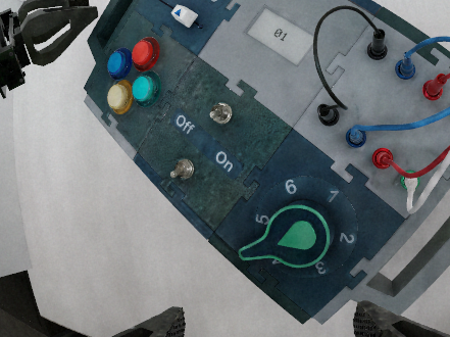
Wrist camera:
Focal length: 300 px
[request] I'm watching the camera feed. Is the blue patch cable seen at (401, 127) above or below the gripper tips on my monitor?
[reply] Above
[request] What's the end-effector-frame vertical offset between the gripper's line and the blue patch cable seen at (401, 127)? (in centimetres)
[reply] Up 6.4 centimetres
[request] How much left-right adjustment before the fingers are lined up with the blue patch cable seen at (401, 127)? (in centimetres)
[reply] Right 5.4 centimetres
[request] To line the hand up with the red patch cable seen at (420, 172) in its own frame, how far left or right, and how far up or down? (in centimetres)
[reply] Right 6.8 centimetres, up 4.4 centimetres
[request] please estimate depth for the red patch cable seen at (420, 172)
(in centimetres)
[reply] 12.3 centimetres
